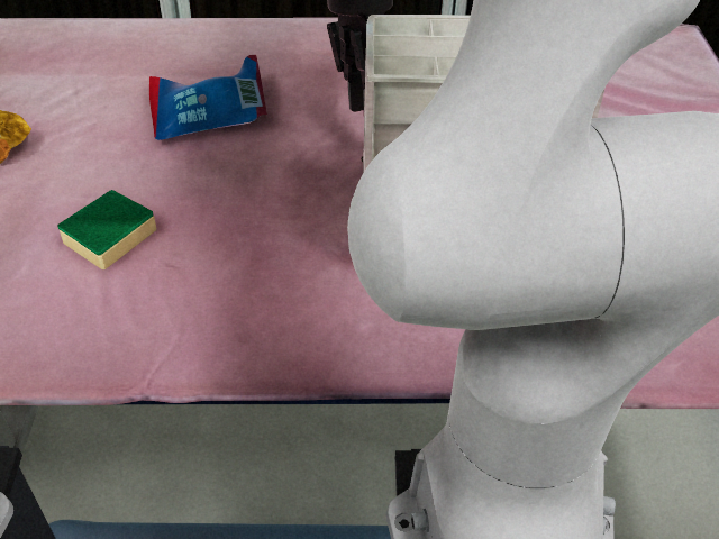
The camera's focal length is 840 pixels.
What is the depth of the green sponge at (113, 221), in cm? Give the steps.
Actual size ~ 8.6 cm
Opposite edges: (75, 251), (139, 203)
Apparent size = sqrt((139 - 75)**2 + (251 - 203)**2) = 80 px
Depth = focal length * actual size / apparent size = 840 * 8.6 / 80 = 90.3 cm
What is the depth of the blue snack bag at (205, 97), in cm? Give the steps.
Actual size ~ 14.7 cm
Opposite edges: (150, 108), (262, 86)
Apparent size = sqrt((262 - 150)**2 + (108 - 86)**2) = 114 px
Depth = focal length * actual size / apparent size = 840 * 14.7 / 114 = 108.3 cm
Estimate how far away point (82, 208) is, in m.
0.930
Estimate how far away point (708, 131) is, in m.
0.430
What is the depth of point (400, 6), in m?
1.659
